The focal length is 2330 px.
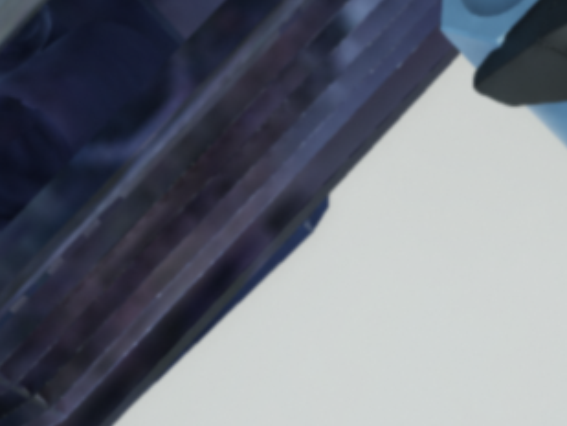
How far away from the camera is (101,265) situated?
0.90 meters

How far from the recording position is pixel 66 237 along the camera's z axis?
80.1 centimetres

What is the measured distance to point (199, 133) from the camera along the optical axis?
86.7 cm

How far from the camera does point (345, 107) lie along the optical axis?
1006 mm

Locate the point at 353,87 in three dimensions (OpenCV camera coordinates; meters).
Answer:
(0.029, -0.053, 0.976)

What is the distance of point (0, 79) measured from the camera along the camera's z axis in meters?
0.84

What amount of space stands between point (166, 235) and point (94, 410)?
0.352 feet

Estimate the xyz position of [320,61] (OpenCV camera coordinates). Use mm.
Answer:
(14, -59, 905)

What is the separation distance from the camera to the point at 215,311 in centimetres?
102.2

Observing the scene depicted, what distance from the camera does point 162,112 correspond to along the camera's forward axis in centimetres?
79.3

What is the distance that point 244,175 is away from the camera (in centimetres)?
93.7

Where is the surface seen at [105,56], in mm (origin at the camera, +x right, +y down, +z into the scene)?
(-66, -58, 866)

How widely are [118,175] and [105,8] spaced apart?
0.13 m

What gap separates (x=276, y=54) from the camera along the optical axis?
0.87m
